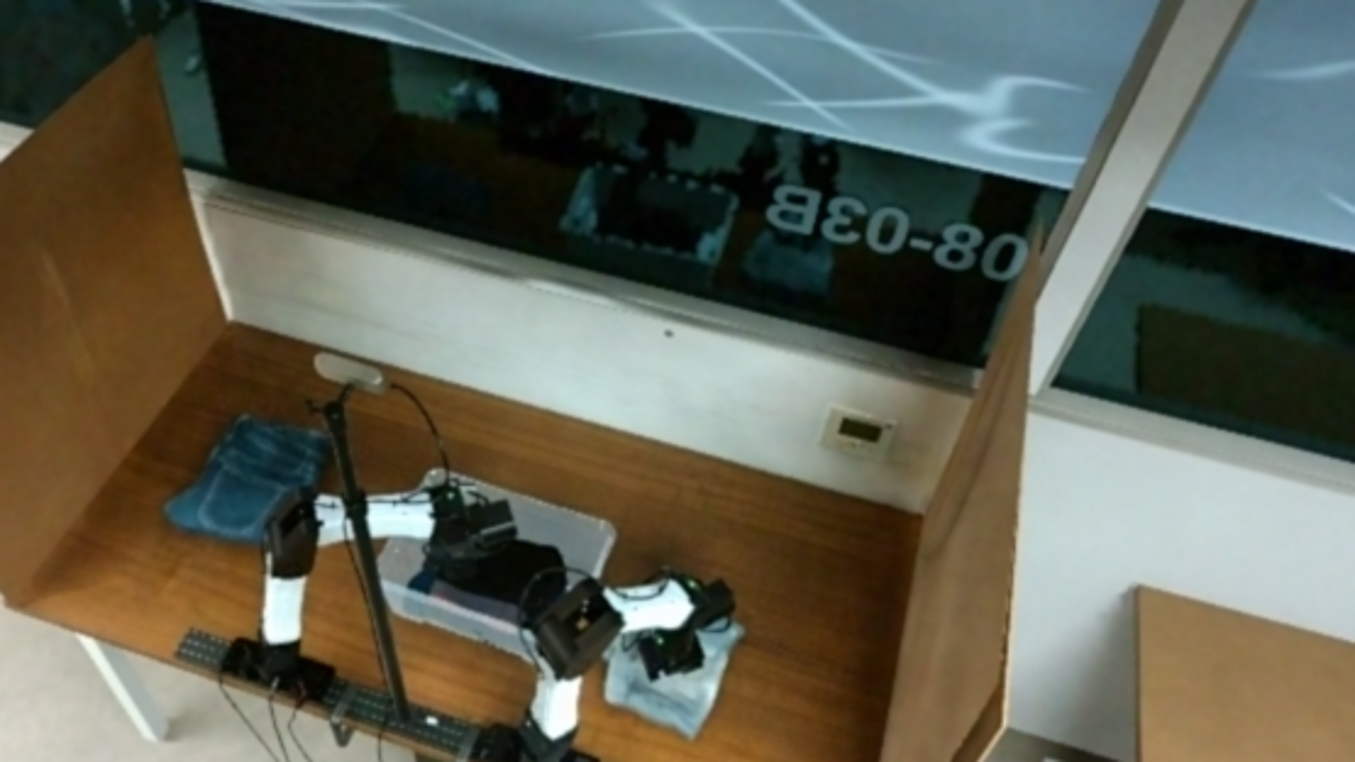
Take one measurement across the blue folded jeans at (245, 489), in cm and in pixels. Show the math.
Actual size ≈ 28.7 cm
Endpoints: (210, 534), (296, 427)
Apparent size = sqrt((296 - 210)^2 + (534 - 427)^2) = 137 px
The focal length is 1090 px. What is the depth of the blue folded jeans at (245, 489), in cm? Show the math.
Depth = focal length * actual size / apparent size = 1090 * 28.7 / 137 = 228.3 cm
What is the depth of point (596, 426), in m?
2.385
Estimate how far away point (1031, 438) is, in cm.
201.3
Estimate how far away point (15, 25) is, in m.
2.161
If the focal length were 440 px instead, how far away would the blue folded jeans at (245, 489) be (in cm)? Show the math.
Depth = focal length * actual size / apparent size = 440 * 28.7 / 137 = 92.2 cm
